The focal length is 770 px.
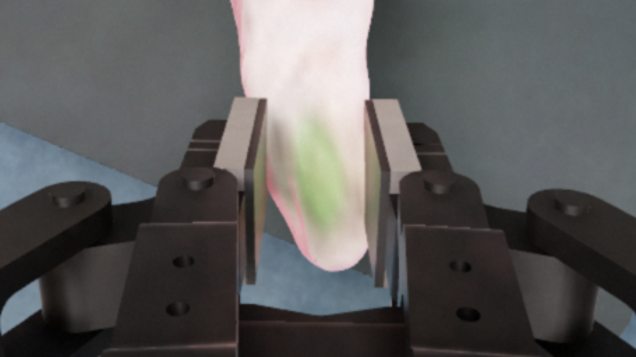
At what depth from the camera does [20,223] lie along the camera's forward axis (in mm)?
104

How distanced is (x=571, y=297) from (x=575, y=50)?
0.106m

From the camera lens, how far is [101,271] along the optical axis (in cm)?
11.0

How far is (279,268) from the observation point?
20.7 centimetres

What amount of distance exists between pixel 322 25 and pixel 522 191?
8.1 cm

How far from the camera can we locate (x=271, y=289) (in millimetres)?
207

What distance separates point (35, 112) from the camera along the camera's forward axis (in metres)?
0.201

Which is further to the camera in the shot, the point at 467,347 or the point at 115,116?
the point at 115,116

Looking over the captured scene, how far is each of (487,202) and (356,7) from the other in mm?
75

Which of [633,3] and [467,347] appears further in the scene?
[633,3]

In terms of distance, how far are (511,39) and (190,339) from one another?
5.87 inches

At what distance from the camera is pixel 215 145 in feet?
0.463

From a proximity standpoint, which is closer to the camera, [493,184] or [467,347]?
[467,347]

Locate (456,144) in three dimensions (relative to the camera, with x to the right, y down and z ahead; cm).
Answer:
(3.6, -0.9, 20.2)

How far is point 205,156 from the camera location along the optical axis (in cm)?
13.7

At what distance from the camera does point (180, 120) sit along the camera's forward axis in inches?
7.92

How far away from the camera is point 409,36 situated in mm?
200

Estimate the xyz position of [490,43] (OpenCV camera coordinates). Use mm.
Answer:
(45, -35, 200)

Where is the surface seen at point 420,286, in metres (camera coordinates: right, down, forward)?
(0.011, 0.012, 0.084)

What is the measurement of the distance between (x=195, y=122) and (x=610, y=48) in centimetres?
11.0

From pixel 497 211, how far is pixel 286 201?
4.9 centimetres
